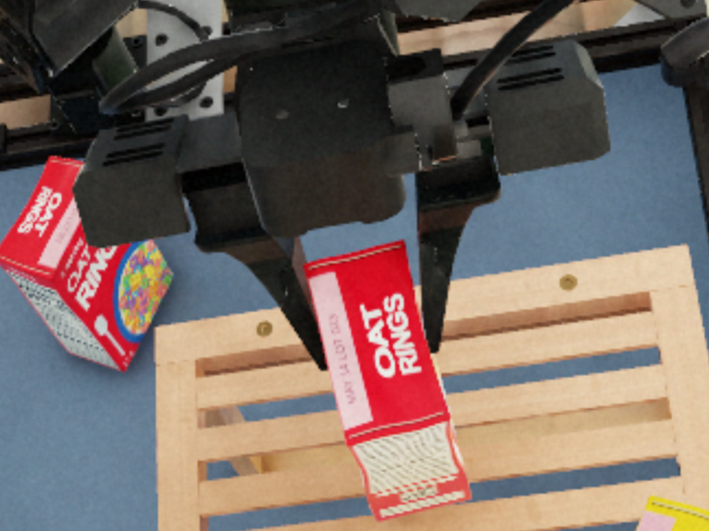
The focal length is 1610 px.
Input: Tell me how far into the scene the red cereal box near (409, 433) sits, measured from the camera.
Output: I'd estimate 0.573 meters.
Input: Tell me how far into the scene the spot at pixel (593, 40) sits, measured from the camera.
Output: 0.993 meters or so.
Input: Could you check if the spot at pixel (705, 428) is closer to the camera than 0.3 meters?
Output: no
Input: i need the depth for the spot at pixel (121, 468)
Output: It's roughly 0.938 meters from the lens.
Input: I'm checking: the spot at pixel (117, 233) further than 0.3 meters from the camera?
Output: yes
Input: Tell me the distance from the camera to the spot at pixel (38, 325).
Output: About 0.996 meters.
